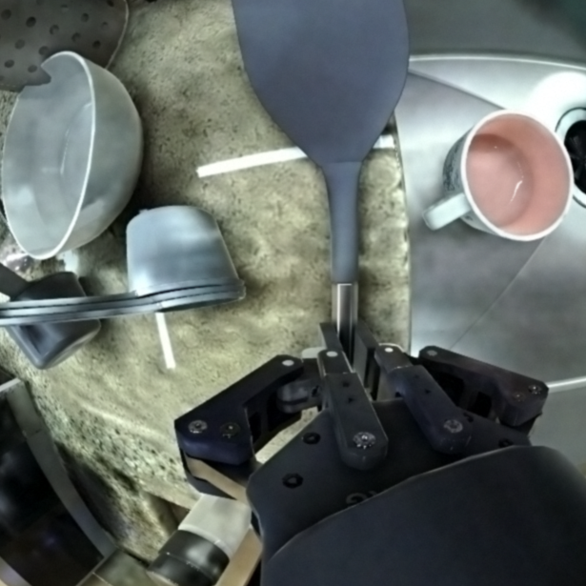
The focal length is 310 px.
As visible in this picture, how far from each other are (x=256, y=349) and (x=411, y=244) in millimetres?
193

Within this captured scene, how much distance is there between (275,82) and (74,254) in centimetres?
23.3

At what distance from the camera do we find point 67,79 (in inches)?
6.08

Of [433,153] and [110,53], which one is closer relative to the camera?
[110,53]

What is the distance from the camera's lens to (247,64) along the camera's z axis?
0.13 meters

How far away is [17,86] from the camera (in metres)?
0.13

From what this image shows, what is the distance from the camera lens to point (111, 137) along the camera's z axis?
5.42 inches

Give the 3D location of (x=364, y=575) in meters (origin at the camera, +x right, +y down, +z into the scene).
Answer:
(0.010, 0.036, 0.027)

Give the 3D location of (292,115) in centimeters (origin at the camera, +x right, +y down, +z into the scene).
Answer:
(0.0, -9.1, 14.1)

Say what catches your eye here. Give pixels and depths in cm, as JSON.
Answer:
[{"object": "gray utensil", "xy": [321, 83], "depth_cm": 12.9}, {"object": "mug", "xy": [527, 191], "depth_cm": 23.6}, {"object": "utensil holder", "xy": [20, 35], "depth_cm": 9.2}, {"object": "gray measuring cups", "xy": [170, 271], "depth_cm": 13.4}, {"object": "grey bowl", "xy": [94, 129], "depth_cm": 12.3}]

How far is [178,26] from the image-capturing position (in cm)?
15.4

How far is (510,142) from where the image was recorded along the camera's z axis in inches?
8.85

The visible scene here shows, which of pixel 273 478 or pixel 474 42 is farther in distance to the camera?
pixel 474 42

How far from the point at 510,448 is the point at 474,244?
11.55 inches

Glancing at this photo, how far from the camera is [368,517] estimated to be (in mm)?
36

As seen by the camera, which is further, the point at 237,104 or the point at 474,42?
the point at 474,42

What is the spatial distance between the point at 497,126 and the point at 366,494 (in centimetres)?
28.4

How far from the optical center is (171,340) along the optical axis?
22.1 centimetres
